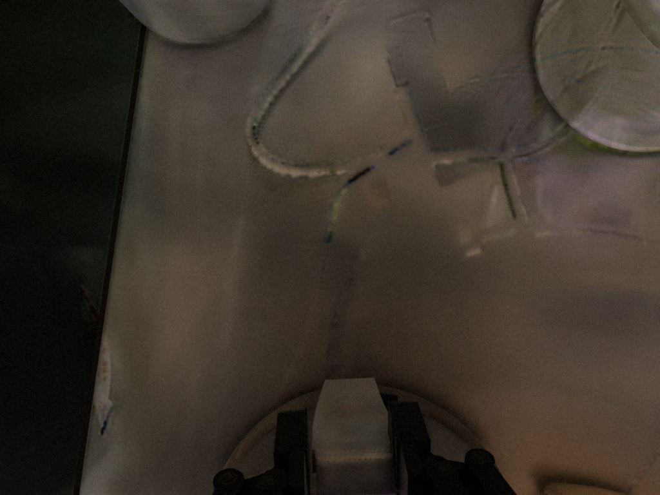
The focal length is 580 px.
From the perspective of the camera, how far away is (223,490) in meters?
0.14

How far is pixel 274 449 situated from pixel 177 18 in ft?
1.04

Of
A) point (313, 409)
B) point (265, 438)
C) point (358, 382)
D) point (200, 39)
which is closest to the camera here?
point (358, 382)

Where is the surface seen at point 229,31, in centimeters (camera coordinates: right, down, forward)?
(-7.3, -15.6, 41.8)

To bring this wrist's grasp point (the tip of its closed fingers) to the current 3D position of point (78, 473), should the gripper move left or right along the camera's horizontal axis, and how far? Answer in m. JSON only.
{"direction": "left", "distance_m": 0.182}

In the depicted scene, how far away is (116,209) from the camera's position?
1.383ft

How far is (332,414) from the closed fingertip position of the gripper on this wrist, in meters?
0.02

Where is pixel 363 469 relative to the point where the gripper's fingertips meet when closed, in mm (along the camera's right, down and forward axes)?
(4, 11, -9)

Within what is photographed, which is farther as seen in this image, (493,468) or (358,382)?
(358,382)

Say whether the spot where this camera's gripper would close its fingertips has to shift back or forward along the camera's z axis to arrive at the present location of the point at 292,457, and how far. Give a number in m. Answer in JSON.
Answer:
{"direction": "back", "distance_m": 0.024}

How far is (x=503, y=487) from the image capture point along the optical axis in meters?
0.14

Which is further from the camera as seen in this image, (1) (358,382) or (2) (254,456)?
(2) (254,456)

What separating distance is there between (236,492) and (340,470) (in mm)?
36

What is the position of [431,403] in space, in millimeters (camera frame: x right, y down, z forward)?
(68, 104, 387)

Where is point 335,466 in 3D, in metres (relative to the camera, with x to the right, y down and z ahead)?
(0.002, 0.062, 0.164)

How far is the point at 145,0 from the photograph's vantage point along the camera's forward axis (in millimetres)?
356

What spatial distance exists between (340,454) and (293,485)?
0.03 metres

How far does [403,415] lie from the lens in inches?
6.34

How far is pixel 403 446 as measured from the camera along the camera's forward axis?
0.15 meters

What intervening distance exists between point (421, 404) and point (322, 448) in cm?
22.4

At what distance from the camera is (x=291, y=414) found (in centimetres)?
16.5

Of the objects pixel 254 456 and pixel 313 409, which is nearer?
pixel 254 456

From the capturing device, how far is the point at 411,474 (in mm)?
141

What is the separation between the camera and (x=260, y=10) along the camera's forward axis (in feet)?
1.39

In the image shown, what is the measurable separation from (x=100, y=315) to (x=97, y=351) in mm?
26

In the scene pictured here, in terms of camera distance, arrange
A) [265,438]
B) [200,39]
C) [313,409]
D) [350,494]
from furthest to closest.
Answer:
[200,39], [313,409], [265,438], [350,494]
